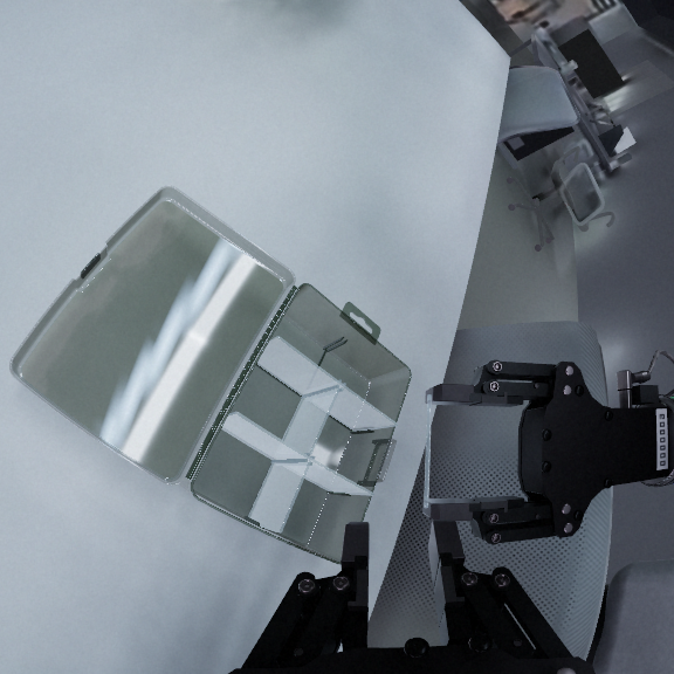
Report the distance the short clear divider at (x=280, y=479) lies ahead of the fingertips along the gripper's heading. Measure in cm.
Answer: 9.8
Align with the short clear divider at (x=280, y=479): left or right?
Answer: left
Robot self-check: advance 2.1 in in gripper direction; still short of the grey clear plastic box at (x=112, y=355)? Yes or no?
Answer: yes
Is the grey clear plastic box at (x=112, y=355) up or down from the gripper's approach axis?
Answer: up
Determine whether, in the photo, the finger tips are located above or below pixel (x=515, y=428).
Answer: below
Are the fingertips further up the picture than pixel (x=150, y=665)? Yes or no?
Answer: yes
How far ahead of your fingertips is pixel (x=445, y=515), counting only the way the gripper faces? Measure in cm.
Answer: 2.8
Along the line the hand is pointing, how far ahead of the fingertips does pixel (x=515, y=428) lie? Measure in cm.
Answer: 23.9
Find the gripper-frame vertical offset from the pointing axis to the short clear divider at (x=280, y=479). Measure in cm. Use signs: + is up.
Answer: -5.8
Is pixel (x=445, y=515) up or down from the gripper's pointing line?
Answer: down
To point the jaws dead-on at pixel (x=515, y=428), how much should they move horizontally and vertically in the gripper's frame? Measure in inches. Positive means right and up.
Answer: (+5.4, -4.4)
